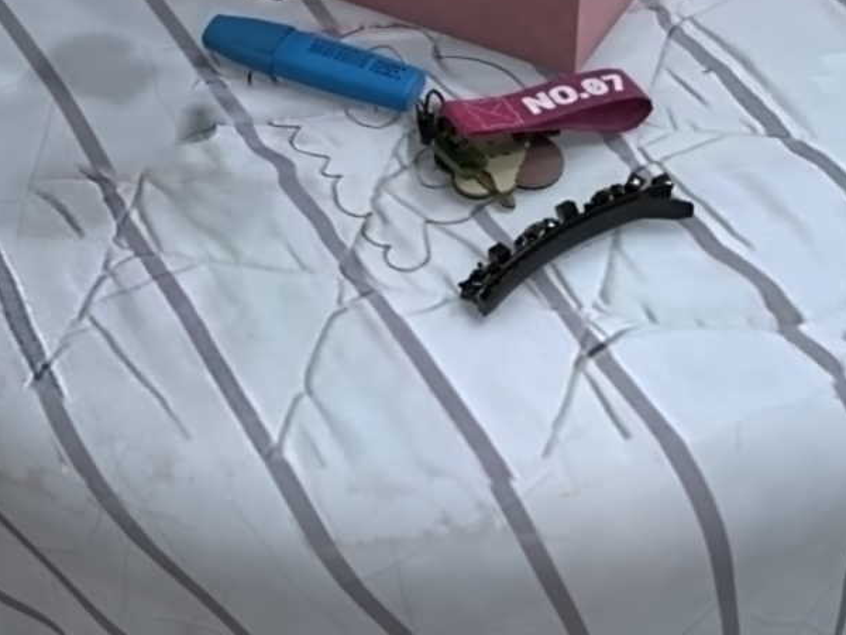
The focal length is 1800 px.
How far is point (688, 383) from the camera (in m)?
0.673
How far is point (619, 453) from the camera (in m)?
0.658
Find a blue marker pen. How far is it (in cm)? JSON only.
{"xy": [336, 74], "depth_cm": 77.2}
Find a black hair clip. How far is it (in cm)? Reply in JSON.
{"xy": [632, 209], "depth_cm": 71.7}
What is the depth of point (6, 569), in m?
0.761
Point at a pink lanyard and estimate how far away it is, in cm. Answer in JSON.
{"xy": [607, 96], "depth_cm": 74.4}
